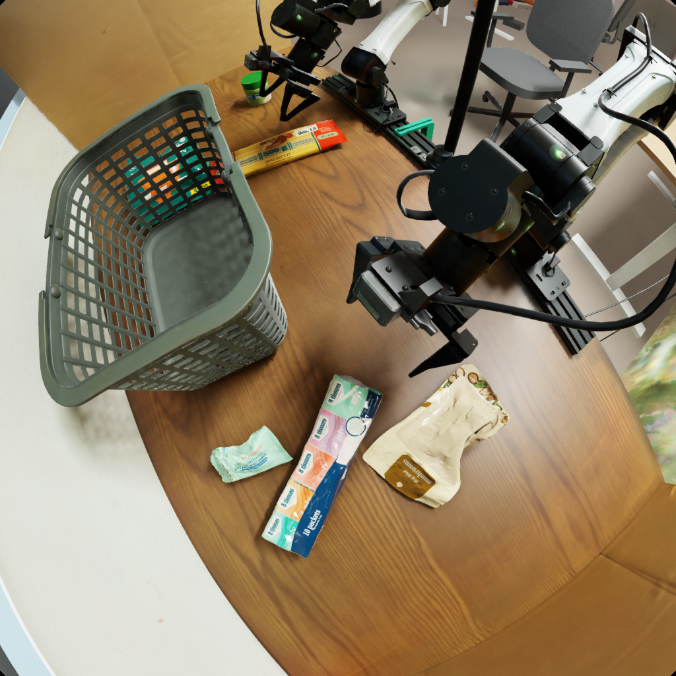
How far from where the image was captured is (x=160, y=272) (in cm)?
56.5

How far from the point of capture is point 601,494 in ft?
1.307

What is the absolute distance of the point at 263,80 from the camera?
49.7 centimetres

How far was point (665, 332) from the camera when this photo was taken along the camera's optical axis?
3.343 ft

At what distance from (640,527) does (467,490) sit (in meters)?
0.378

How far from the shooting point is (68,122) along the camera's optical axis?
0.612 meters

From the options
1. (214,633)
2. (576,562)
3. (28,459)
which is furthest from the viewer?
(576,562)

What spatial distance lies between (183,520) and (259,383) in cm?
28.9

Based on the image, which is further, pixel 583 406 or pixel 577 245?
pixel 577 245

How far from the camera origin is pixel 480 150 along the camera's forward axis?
0.176m

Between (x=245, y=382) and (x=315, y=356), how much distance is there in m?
0.125

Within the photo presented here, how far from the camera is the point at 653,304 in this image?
0.124 metres

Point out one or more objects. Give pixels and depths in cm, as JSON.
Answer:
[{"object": "teal small packet", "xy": [269, 447], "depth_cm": 45.3}, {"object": "grey plastic basket", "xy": [204, 252], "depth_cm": 56.4}]

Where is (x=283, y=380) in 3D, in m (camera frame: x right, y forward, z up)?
(-0.087, 0.513, -0.068)

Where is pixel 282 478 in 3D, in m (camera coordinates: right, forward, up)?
(-0.087, 0.472, -0.219)

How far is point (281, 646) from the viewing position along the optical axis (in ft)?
1.266

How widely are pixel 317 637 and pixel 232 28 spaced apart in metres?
1.538

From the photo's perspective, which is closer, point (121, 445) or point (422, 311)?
point (422, 311)
